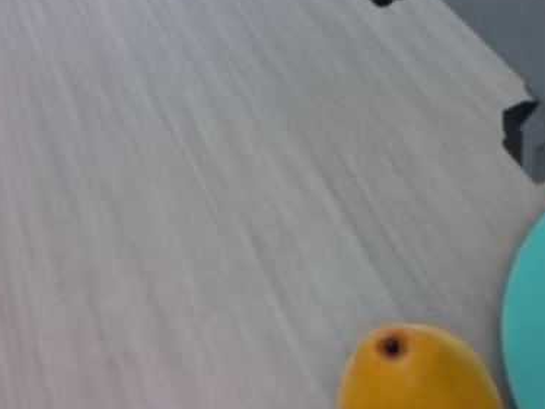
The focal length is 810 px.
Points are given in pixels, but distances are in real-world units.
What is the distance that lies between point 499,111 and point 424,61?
0.224ft

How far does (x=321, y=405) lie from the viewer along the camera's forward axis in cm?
40.2

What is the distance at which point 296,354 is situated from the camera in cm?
42.3

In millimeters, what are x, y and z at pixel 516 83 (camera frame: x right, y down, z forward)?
(156, -77, 513)

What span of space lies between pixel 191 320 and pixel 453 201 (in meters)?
0.163

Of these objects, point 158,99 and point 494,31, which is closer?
point 494,31

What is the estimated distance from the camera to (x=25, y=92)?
60.4cm

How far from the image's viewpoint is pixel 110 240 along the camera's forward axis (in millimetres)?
497

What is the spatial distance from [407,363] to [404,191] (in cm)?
17.4

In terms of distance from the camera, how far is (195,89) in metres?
0.569

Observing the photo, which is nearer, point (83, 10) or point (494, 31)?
point (494, 31)

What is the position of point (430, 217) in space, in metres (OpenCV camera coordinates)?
(0.090, 0.007, 0.460)

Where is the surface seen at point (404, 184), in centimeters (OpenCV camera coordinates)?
(7.8, -1.2, 47.9)

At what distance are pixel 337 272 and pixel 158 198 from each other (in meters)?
0.130

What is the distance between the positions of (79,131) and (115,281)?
13.6 centimetres

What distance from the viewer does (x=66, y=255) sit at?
49.6 centimetres

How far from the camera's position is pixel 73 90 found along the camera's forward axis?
1.950ft

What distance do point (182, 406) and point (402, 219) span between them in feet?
0.523

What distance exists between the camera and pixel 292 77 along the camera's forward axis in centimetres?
55.8

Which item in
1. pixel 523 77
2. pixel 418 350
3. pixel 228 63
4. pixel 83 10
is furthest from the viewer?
pixel 83 10

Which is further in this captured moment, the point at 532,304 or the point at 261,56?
the point at 261,56

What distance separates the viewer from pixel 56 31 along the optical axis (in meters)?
0.646

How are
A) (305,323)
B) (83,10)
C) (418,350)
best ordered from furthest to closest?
(83,10) → (305,323) → (418,350)
